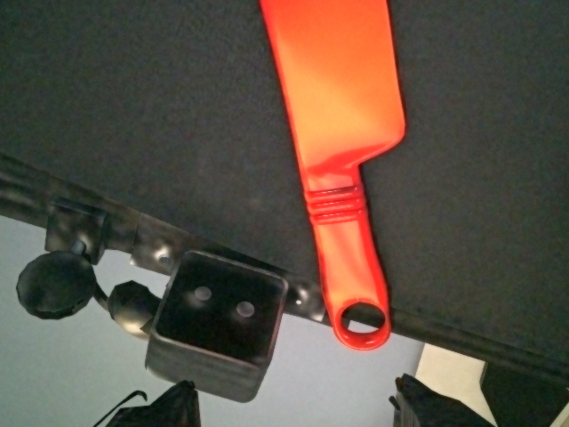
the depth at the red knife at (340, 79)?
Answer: Around 23.1 cm.
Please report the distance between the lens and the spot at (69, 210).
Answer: Around 27.3 cm.
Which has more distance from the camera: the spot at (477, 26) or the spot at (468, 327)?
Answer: The spot at (468, 327).
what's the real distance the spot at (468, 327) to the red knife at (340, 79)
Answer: Around 12.0 cm.
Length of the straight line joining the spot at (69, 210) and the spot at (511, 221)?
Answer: Around 17.0 cm.
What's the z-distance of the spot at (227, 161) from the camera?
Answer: Around 25.8 cm.
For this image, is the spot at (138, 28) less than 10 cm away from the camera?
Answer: Nope.
